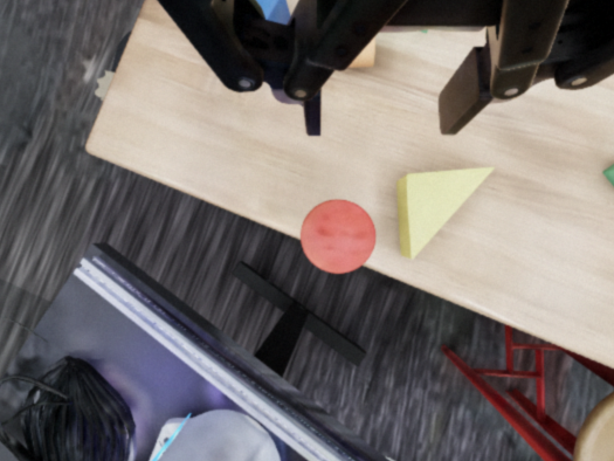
Looking at the red cylinder at (x=326, y=234), how wide is it? Use a full sentence. Edge to edge, the red cylinder at (x=326, y=234) spans 4cm.
How far would I have to move to get from the red cylinder at (x=326, y=234) to the yellow triangular block at (x=452, y=190) in a straight line? Use a full sentence. Measured in 3D, the distance from the red cylinder at (x=326, y=234) to the yellow triangular block at (x=452, y=190) is 16cm.
